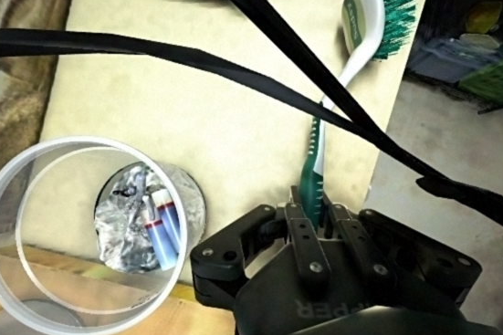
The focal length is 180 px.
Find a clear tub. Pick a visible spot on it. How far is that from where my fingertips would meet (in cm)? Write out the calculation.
Where the fingertips would meet: at (305, 195), depth ≈ 17.0 cm
Clear tub: at (94, 279), depth ≈ 13.3 cm
Forward = object depth - fingertip depth = 13.3 - 17.0 = -3.7 cm
Right of the fingertips ≈ -16.2 cm
Down from the fingertips ≈ 5.9 cm
Straight-line distance = √(forward² + right² + down²) = √((-3.7)² + (-16.2)² + 5.9²) = 17.6 cm
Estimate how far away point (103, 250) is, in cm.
14.7
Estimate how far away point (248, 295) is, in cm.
6.4
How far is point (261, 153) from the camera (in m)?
0.17
